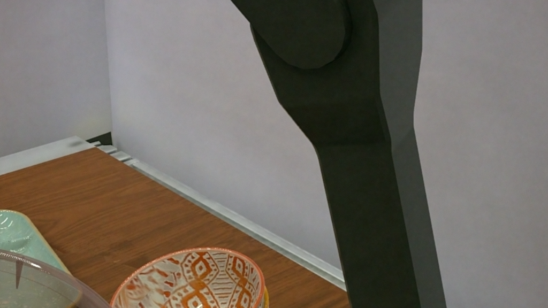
**Question:** closest to cam between the spot at pixel (64, 36) and the spot at pixel (100, 229)?
**Answer:** The spot at pixel (64, 36) and the spot at pixel (100, 229) differ in depth, and the closer of them is the spot at pixel (100, 229).

**Question:** what is distance of the spot at pixel (121, 140) to the camera
**Answer:** Relative to the camera, the spot at pixel (121, 140) sits at a depth of 129.4 cm.

**Question:** How far apart are the spot at pixel (153, 62) and the spot at pixel (546, 121) in real space, point to point?
**Answer:** The distance from the spot at pixel (153, 62) to the spot at pixel (546, 121) is 54.3 cm.

**Question:** Give me the range from the camera to the spot at pixel (153, 62).
**Answer:** The photo places the spot at pixel (153, 62) at a depth of 118.8 cm.

**Question:** How much distance lies between the spot at pixel (532, 53) and the spot at pixel (64, 36), point to point?
**Answer:** Between the spot at pixel (532, 53) and the spot at pixel (64, 36), the distance is 63.1 cm.

**Question:** How far back from the lens is the spot at pixel (97, 181)?
**Answer:** From the viewpoint of this photo, the spot at pixel (97, 181) is 113.3 cm away.

**Question:** How far does the spot at pixel (546, 121) lie from the point of view of this shot?
**Answer:** The camera is separated from the spot at pixel (546, 121) by 78.5 cm.

